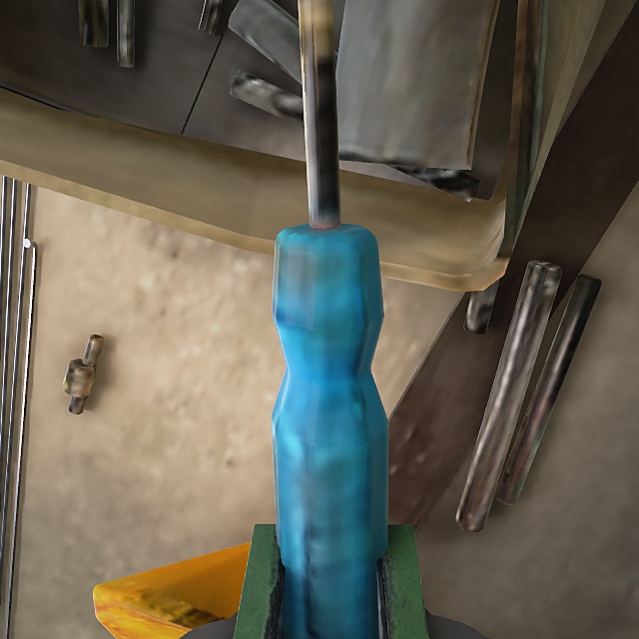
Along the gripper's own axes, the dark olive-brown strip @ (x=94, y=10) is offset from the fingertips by 8 centimetres to the left, 13 centimetres up and 12 centimetres forward.
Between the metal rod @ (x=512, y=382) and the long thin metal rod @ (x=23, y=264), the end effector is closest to the metal rod.
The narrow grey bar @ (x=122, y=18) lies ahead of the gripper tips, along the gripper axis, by 12 centimetres.
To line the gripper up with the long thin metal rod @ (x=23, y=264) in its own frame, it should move 14 centimetres to the left and 3 centimetres up.
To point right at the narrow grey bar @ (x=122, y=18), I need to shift 8 centimetres to the left and 13 centimetres up.
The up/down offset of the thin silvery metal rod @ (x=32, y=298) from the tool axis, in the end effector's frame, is 2 centimetres up.
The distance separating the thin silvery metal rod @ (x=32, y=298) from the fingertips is 21 centimetres.
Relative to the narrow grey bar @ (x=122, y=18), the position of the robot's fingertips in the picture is lower.
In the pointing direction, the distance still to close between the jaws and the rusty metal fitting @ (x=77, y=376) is 14 centimetres.
